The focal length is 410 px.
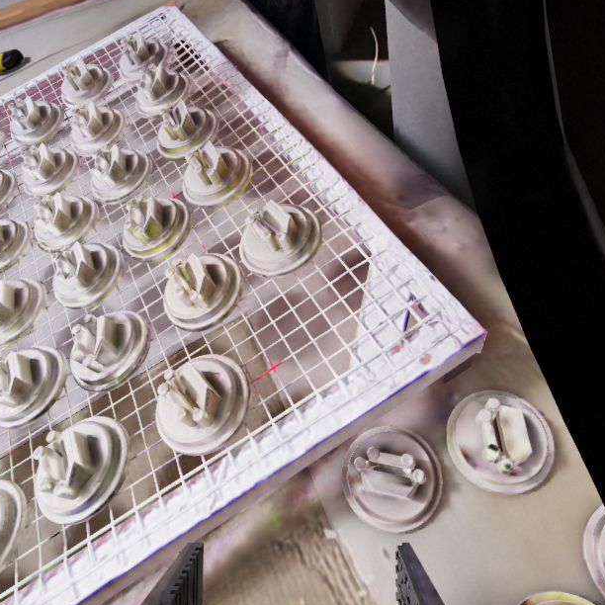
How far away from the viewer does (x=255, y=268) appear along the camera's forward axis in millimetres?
312

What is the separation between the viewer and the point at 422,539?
0.258 meters

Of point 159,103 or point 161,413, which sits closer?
point 161,413

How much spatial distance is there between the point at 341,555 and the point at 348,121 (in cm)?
42.4

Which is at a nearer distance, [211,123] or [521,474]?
[521,474]

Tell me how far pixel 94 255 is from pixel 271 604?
11.91 inches

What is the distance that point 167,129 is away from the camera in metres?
0.392

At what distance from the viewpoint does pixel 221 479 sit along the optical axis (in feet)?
0.812

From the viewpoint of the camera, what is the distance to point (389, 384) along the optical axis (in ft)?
0.812

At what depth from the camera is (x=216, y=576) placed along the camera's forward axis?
0.918 feet

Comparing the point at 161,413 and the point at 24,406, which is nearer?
the point at 161,413

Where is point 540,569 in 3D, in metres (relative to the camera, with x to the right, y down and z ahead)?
(0.140, 0.157, 0.235)

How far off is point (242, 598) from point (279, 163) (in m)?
0.397

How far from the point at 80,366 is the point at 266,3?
38.93 inches

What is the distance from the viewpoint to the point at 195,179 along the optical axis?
1.210 feet

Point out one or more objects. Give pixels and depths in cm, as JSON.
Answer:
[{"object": "white wire tray", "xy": [414, 367], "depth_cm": 24.8}, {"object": "white disc", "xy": [197, 426], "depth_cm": 25.7}]

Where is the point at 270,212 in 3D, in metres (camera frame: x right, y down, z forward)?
(-0.023, -0.067, 0.307)

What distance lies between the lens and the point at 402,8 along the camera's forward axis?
0.507 ft
